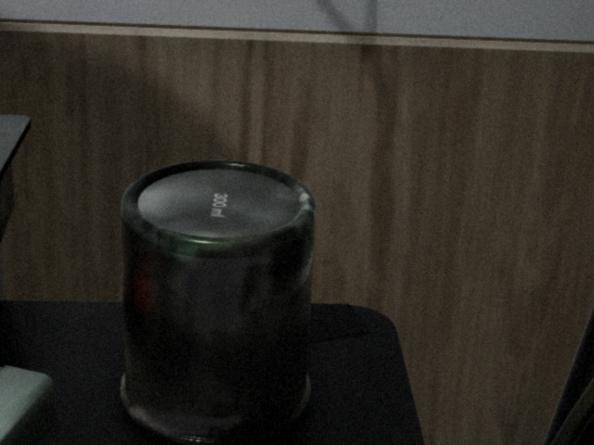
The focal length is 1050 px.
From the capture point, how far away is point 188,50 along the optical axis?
828 millimetres

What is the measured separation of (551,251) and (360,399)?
0.61 meters

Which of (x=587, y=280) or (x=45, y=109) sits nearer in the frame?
(x=45, y=109)

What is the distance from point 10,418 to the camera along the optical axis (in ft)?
0.82

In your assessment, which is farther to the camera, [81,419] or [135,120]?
[135,120]

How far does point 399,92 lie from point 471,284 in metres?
0.20

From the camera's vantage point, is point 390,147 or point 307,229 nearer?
point 307,229

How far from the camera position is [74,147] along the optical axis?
0.86 m

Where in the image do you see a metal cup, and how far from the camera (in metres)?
[245,324], 0.305 metres

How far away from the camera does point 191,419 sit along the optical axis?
1.045 ft

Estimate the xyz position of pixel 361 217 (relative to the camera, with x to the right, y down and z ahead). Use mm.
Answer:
(55, -4, 901)

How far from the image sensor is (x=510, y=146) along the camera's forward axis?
87.5cm

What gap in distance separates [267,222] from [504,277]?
65.4 centimetres

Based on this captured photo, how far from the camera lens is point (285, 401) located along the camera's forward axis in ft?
1.08

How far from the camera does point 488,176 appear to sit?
0.89m

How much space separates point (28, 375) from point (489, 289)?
2.344 ft

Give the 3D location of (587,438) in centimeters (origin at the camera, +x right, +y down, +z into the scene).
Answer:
(6.1, 4.6, 22.3)

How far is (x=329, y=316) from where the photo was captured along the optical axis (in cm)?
39.3
